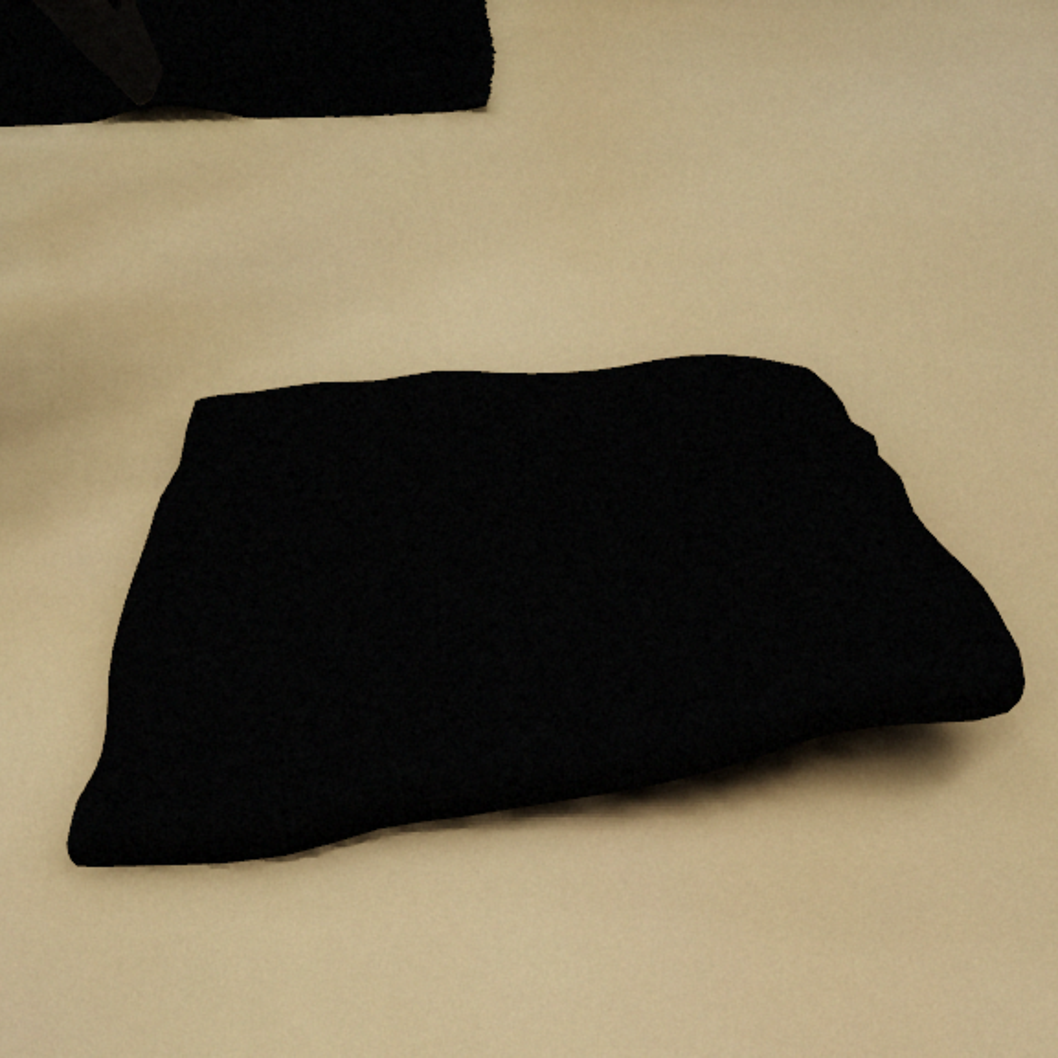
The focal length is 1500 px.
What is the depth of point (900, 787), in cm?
27.3
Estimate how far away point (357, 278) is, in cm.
45.7
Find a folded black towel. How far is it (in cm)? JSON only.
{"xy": [665, 570], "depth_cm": 29.6}
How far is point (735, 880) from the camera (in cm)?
25.7
